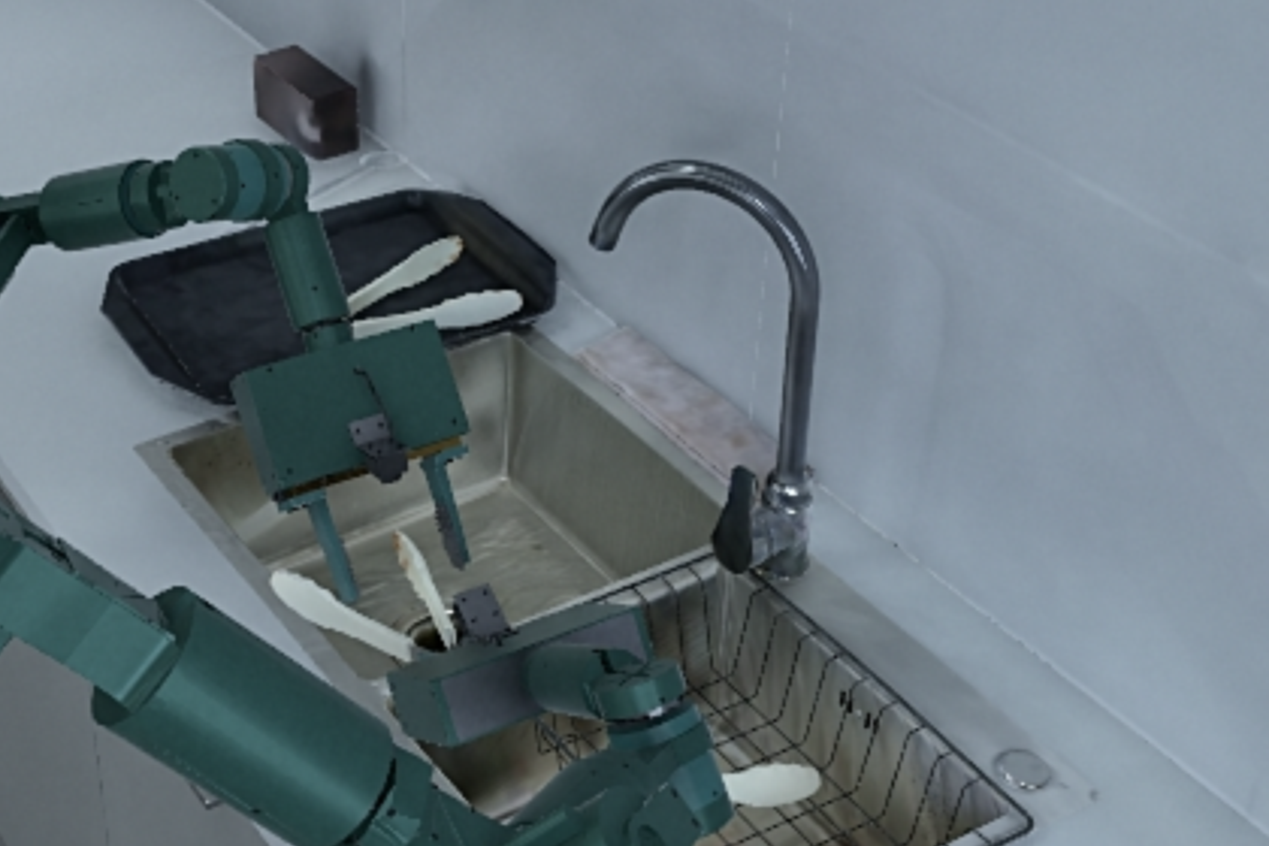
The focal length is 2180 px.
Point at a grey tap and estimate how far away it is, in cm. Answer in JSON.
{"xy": [784, 521], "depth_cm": 176.2}
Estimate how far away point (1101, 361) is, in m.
1.549
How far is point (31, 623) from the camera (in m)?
0.852
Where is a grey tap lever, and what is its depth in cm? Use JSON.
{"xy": [741, 551], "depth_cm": 174.4}
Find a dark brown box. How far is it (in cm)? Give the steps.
Position in the image: (315, 98)
Edge pixels: (253, 60), (359, 144)
Apparent size = √((359 - 253)² + (144 - 60)²) = 135 px
True size ≈ 15.7 cm
Depth = focal length × true size / apparent size = 2180 × 15.7 / 135 = 253.5 cm
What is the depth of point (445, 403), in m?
1.570
